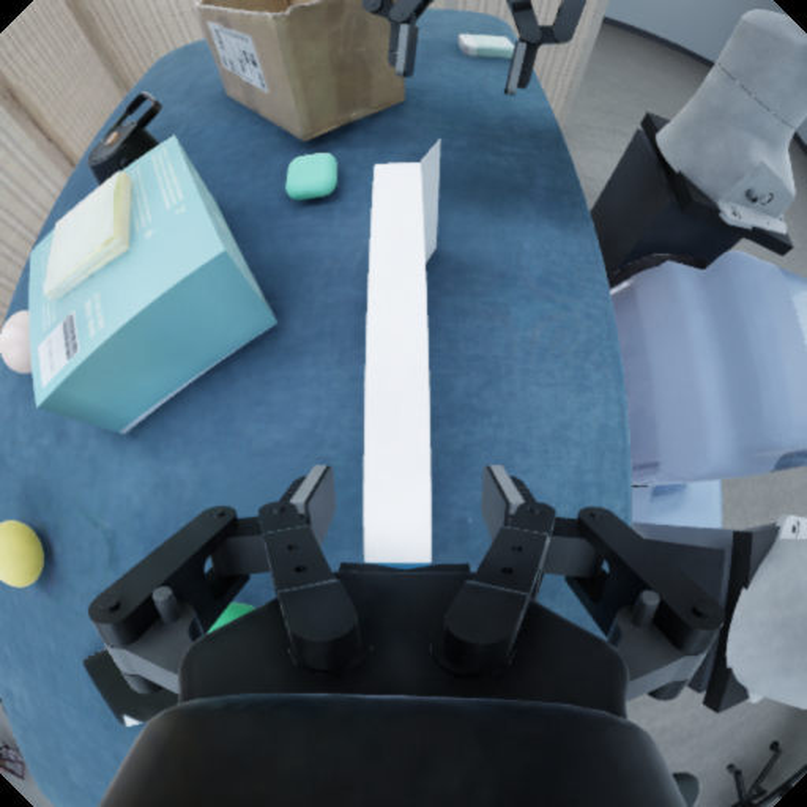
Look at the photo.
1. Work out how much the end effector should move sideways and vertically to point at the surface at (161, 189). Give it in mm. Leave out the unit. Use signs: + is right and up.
-168, +168
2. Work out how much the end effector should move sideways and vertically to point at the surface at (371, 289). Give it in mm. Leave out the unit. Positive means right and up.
-16, +81
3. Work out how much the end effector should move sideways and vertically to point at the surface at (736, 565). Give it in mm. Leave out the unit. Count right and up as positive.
+281, -112
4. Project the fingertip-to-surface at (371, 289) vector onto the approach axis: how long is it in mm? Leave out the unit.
18
